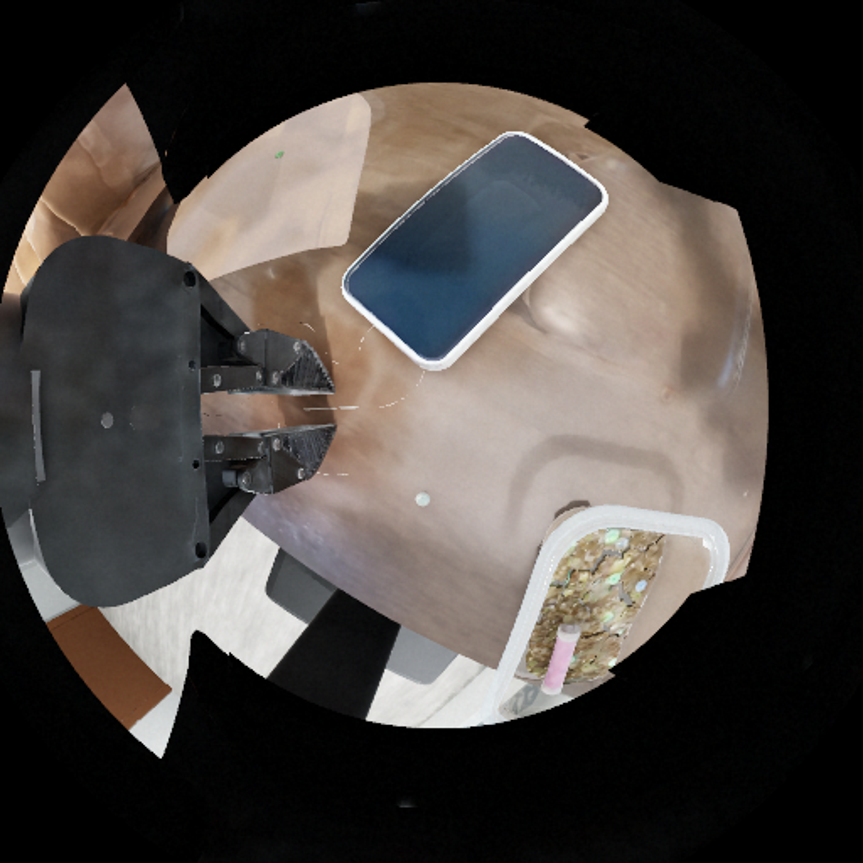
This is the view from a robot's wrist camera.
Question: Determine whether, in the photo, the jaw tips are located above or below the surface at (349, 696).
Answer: In the photo, the jaw tips are above the surface at (349, 696).

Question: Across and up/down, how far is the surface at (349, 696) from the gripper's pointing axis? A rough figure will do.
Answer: Shift 3 inches to the left and 16 inches down.

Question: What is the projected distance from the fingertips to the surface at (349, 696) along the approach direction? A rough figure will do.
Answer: The surface at (349, 696) is 6 inches ahead.

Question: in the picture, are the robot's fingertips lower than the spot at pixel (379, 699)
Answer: No.

